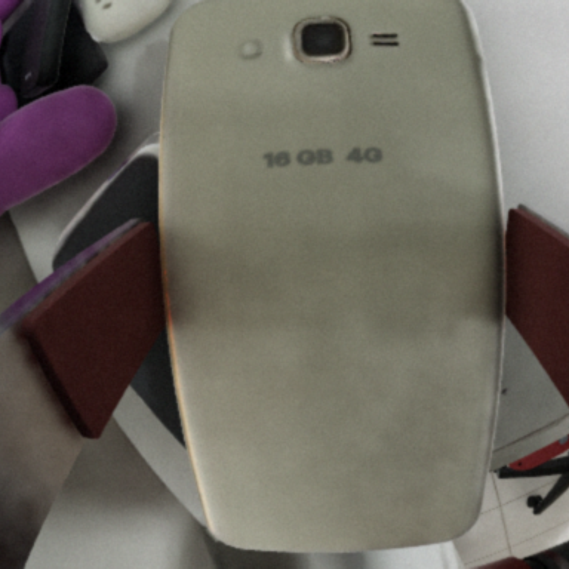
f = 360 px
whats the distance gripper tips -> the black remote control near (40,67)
Distance from the claw tips to the black remote control near (40,67) is estimated at 149 millimeters.

